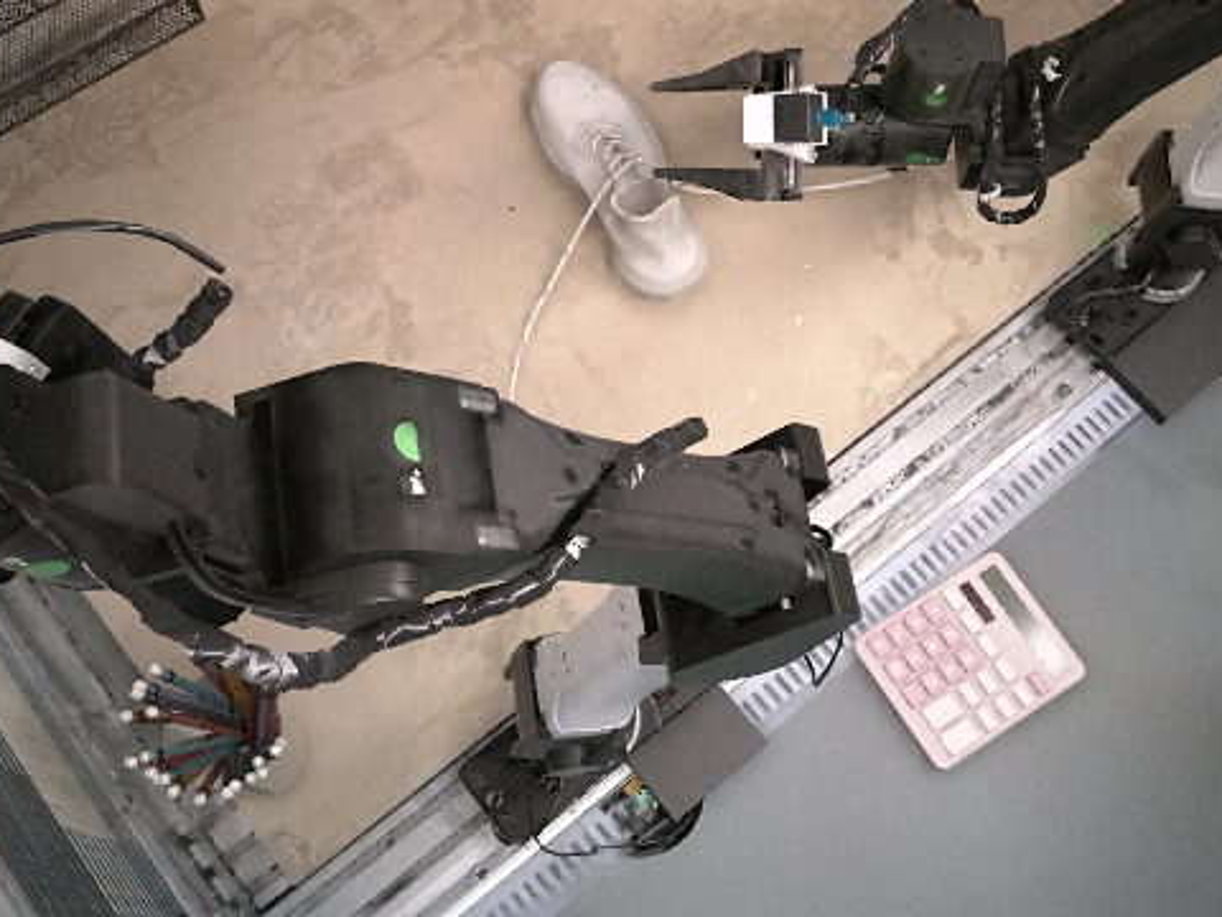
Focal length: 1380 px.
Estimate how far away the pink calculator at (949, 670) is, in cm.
109.8
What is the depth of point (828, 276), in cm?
117.4
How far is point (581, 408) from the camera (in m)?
1.127
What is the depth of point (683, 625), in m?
0.655
